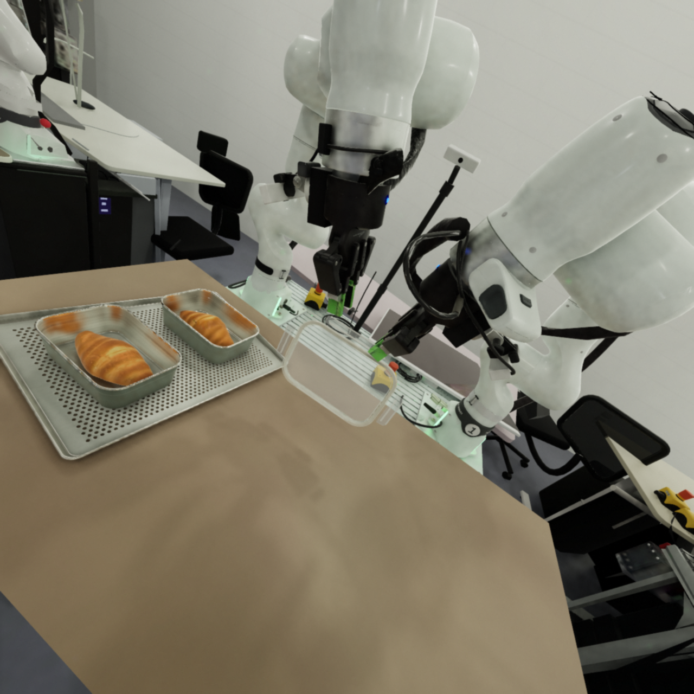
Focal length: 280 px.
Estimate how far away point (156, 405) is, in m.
0.469
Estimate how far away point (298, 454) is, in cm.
52.1
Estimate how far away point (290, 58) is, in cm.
56.3
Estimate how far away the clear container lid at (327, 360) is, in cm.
46.7
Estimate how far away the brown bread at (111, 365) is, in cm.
46.2
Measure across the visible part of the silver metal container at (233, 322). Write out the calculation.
Real span ≈ 19.7 cm
Opposite edges: (169, 294), (244, 352)
Span in the image = sqrt((244 - 169)^2 + (352 - 294)^2) = 95 px
